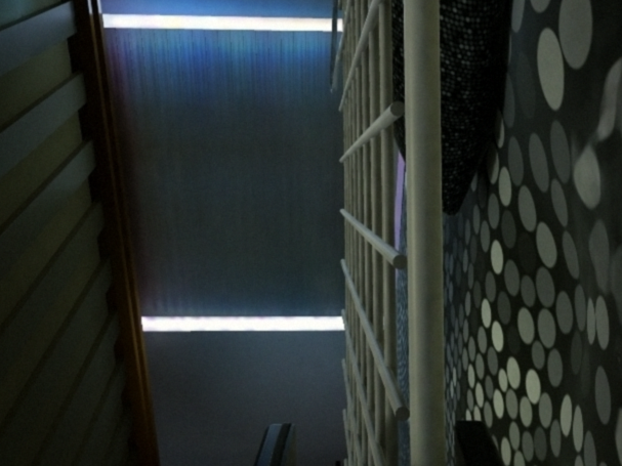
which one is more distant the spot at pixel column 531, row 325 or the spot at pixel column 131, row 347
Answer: the spot at pixel column 131, row 347
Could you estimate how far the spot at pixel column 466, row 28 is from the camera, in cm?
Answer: 58.8 cm
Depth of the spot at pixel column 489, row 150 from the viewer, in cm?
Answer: 72.9 cm
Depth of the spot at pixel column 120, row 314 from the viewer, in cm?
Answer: 169.5 cm
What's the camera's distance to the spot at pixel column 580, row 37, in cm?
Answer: 43.5 cm
